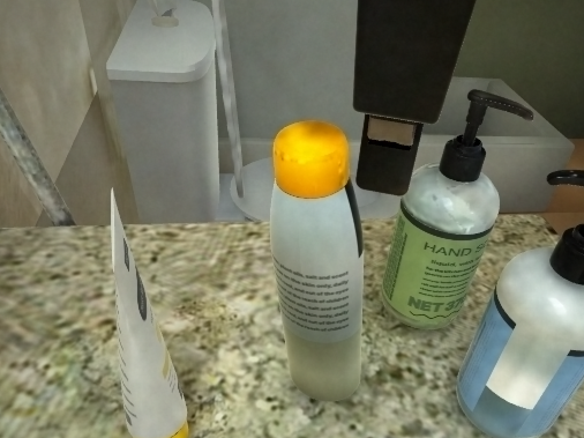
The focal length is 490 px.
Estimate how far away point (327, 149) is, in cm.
20.5
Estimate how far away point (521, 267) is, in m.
0.272
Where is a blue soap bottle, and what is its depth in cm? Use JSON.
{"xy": [537, 359], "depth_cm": 26.6}
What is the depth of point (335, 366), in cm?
30.0
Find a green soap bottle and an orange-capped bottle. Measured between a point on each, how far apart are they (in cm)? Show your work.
Green soap bottle: at (438, 275), depth ≈ 34.7 cm
Orange-capped bottle: at (323, 312), depth ≈ 26.3 cm
Gap in the image plane ≈ 7.9 cm
Depth gap = 34.7 - 26.3 = 8.4 cm
Total distance = √(gap in the image plane² + depth gap²) = √(7.9² + 8.4²) = 11.5 cm
